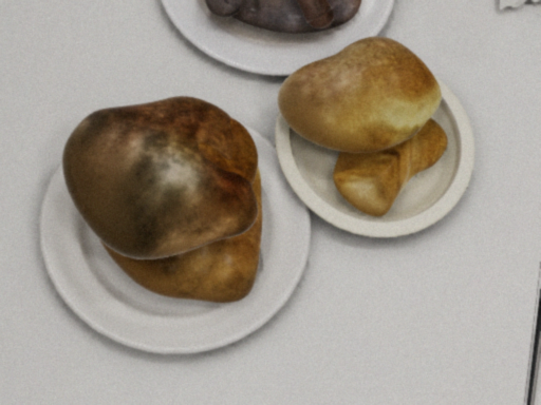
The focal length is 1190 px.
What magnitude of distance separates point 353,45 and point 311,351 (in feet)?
0.713

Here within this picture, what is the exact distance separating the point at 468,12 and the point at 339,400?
33.5cm

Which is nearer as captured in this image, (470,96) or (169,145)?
(169,145)

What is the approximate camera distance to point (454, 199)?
85.7 cm

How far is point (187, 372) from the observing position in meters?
0.804

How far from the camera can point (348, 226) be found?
2.756 ft

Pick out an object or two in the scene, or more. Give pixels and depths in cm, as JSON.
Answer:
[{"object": "golden bread roll", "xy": [385, 80], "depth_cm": 82.2}, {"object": "brown bread roll", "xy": [125, 161], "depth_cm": 76.4}]

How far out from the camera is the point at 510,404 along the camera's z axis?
814 mm

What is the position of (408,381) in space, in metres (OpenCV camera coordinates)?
(0.094, 0.122, 0.814)

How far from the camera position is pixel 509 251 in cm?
86.1

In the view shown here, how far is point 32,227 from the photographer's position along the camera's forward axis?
838mm

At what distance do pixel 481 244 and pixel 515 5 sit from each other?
0.208 meters

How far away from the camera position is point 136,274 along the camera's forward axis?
803 mm

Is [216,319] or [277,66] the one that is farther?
[277,66]

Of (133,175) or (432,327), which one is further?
(432,327)

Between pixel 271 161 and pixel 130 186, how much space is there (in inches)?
5.61

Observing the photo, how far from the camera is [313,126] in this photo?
2.723ft

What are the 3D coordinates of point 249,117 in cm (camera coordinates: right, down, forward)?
(-1.5, -6.3, 88.9)
